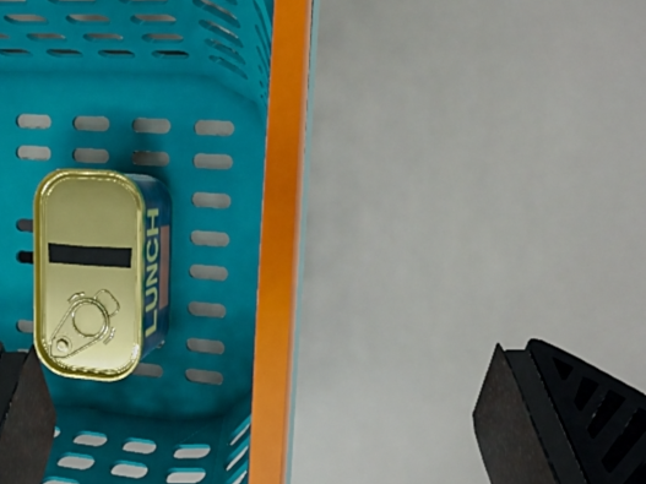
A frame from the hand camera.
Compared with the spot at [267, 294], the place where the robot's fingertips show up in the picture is lower.
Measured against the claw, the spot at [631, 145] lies right.
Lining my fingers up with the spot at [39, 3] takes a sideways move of 3.4 inches to the left.
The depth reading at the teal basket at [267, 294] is 6.1 inches.
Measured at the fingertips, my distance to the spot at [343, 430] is 9.5 inches.
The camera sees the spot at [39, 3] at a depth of 10.0 inches.
